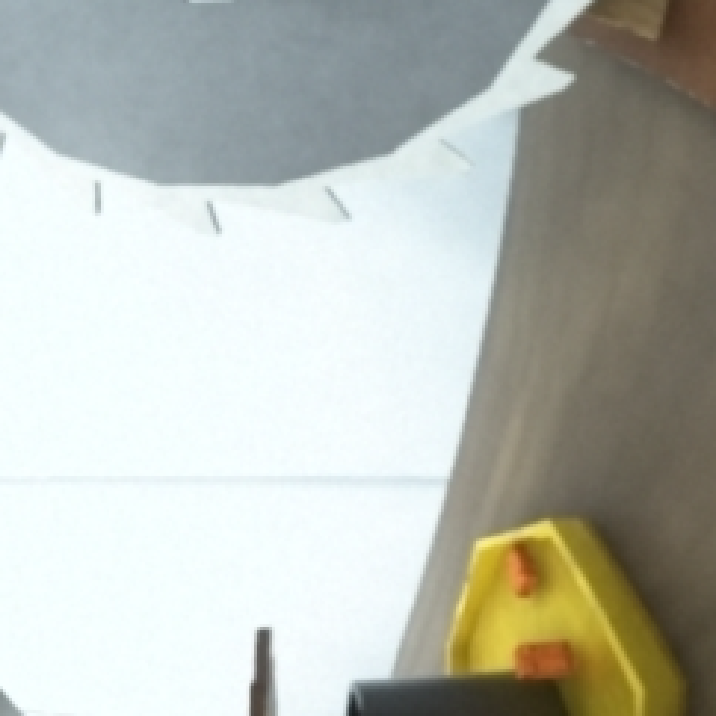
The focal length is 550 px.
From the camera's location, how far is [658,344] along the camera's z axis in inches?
5.85

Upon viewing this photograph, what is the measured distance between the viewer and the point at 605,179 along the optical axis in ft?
0.58

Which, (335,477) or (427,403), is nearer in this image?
(427,403)

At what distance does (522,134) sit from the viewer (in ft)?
0.78

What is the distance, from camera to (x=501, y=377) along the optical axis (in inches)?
10.58

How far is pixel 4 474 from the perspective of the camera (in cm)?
31.2

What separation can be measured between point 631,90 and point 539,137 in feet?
0.23

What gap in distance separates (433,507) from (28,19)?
1.156 ft

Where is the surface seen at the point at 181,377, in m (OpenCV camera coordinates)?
(-0.097, 0.009, 0.298)

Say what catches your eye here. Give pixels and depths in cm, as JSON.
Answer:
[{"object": "large saw blade", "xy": [229, 84], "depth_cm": 10.6}]

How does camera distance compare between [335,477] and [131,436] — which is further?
[335,477]

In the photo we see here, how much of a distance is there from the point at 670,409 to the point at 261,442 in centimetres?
24.0

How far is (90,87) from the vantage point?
103 millimetres

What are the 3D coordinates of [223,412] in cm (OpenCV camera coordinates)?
(-7.8, 3.1, 31.3)

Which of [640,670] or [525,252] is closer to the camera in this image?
[640,670]

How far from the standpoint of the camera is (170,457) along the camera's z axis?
0.32 metres

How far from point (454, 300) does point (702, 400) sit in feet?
0.58

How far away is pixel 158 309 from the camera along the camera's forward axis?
0.906 feet
